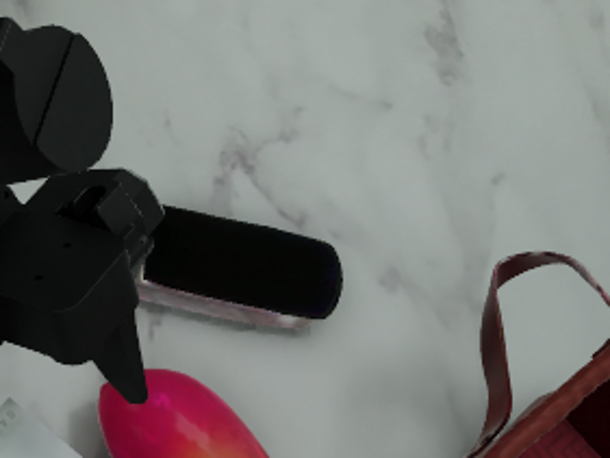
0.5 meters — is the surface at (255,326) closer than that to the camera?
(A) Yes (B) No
B
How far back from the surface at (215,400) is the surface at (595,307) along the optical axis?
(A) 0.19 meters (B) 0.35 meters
A
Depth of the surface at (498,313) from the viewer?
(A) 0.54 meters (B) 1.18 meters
B
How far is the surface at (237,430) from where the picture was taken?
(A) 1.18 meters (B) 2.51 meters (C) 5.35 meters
A
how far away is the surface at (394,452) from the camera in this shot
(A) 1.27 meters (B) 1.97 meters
A
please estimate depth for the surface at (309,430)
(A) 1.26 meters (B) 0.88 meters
A
